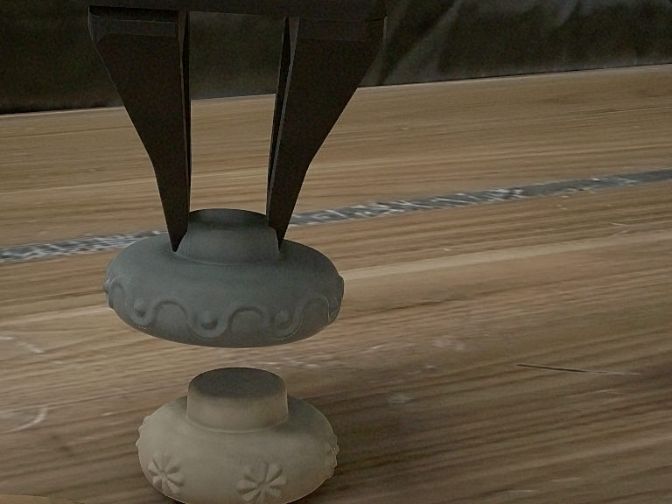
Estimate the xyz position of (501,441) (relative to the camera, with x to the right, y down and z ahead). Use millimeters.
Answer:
(47, 53, 471)

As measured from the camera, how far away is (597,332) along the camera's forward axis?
56.5cm

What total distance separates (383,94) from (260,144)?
0.509 ft

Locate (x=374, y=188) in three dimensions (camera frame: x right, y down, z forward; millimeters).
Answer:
(17, -29, 754)

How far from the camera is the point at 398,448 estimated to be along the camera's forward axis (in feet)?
1.53

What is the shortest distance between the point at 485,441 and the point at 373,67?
55.7 centimetres

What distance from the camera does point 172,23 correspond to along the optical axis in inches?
14.62

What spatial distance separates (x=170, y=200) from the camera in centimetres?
41.2

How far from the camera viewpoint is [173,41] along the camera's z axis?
1.227 feet

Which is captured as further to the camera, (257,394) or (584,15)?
(584,15)

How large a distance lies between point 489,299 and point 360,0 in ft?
0.79

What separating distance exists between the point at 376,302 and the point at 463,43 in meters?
0.46

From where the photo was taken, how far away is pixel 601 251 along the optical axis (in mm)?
661

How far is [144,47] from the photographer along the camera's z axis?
375 millimetres

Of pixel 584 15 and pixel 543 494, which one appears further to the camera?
pixel 584 15

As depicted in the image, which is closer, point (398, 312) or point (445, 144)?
point (398, 312)

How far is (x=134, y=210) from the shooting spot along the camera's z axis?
27.94 inches

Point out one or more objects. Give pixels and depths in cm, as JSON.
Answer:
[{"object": "small cream disc", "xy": [240, 417], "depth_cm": 42.6}, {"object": "blue grey disc", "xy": [220, 268], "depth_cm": 41.5}]
